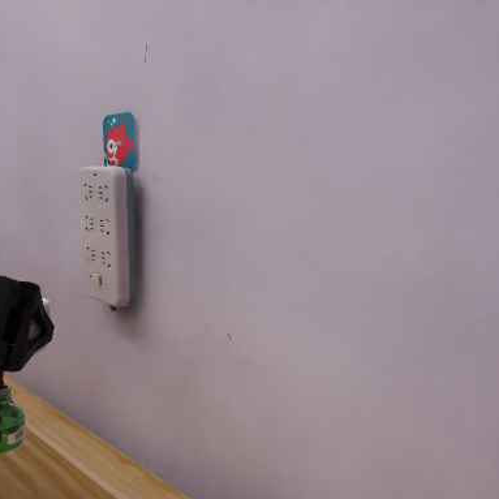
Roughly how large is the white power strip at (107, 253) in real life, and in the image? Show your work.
Physical size ≈ 17.6 cm
Opposite edges: (106, 166), (109, 307)
Size in pixels = √((109 - 106)² + (307 - 166)²) = 141 px
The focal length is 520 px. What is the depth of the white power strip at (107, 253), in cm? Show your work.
Depth = focal length · physical size / size in pixels = 520 · 17.6 / 141 = 64.9 cm
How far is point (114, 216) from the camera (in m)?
0.628
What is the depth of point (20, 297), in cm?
39.4
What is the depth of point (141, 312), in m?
0.673
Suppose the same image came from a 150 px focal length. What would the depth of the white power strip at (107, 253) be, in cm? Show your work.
Depth = focal length · physical size / size in pixels = 150 · 17.6 / 141 = 18.7 cm
